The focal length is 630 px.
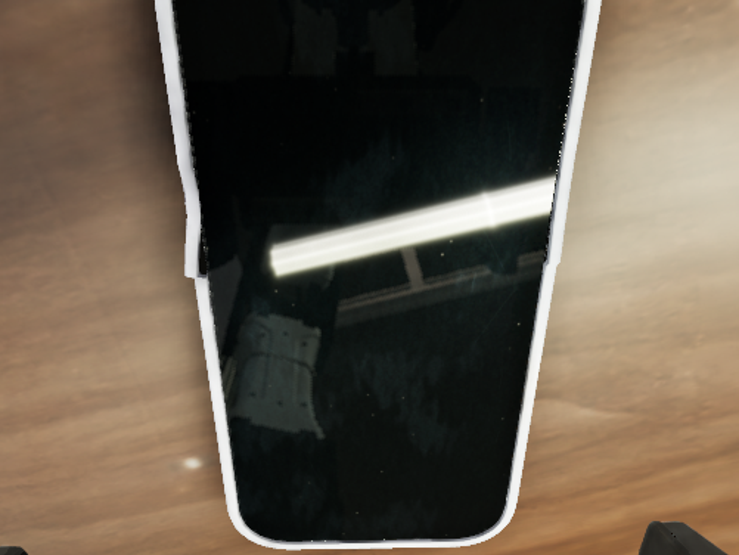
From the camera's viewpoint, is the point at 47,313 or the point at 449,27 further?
the point at 47,313

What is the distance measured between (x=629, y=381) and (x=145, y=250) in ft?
0.404

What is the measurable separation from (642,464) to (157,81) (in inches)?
6.19

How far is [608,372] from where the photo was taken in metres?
0.160

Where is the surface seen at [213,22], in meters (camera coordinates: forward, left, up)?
(0.107, 0.026, 0.043)

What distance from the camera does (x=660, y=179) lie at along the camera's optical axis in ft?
0.447

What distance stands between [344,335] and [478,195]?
4.2 centimetres

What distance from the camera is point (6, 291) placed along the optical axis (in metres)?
0.146

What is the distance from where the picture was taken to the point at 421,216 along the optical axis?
0.410 ft

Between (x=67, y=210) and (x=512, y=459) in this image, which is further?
(x=512, y=459)

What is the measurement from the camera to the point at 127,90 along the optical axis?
0.410 feet

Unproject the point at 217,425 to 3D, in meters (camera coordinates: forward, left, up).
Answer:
(0.149, 0.036, -0.035)

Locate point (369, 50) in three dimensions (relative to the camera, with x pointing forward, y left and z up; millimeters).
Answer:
(110, 0, 39)

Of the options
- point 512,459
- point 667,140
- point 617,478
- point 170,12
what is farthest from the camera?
point 617,478

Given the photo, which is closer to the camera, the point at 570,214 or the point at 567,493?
the point at 570,214

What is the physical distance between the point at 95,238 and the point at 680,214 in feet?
0.426

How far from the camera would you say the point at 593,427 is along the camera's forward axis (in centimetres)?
16.9

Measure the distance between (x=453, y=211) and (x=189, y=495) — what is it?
0.371 ft

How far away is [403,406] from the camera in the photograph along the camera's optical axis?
0.486ft

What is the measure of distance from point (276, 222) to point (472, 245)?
4.0 centimetres

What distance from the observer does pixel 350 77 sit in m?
0.112

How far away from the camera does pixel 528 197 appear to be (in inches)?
4.86

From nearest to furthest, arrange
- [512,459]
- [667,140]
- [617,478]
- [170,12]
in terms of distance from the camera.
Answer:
[170,12]
[667,140]
[512,459]
[617,478]
